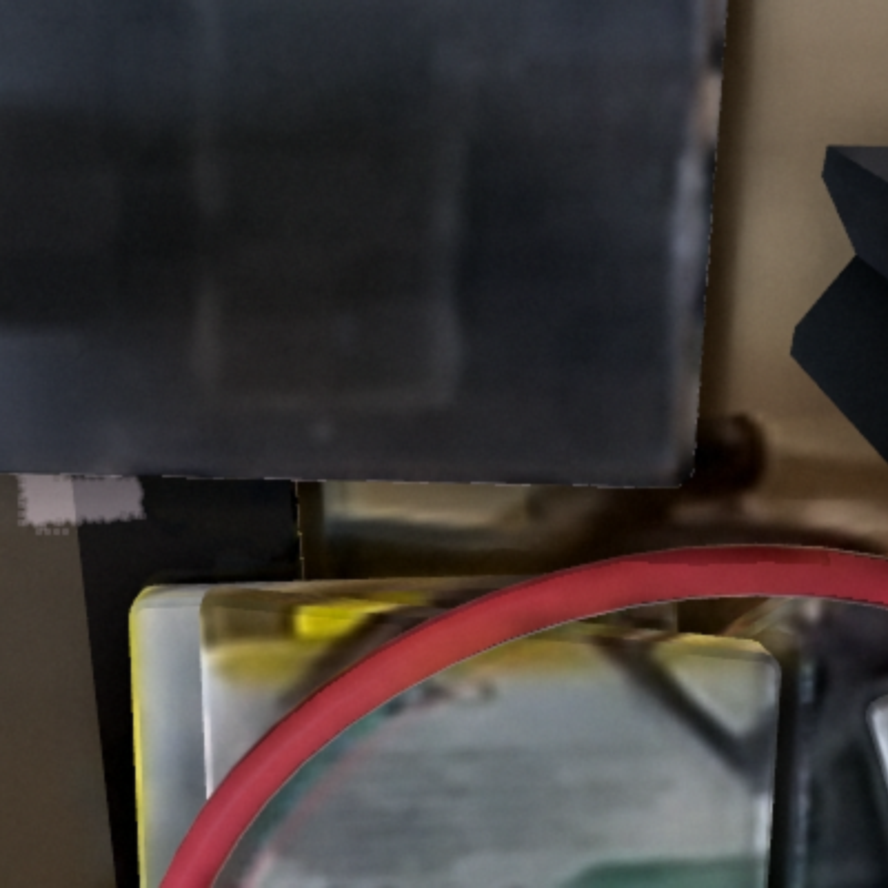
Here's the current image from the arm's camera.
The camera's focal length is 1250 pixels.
alignment offset from the gripper's centerline to the point at (174,32): 0.017m to the left, 0.016m up
jaw tips to the point at (174,32) forward along the approach axis: 0.006m
gripper-frame in-plane gripper move to the point at (806,291): 0.052m to the right, 0.012m down
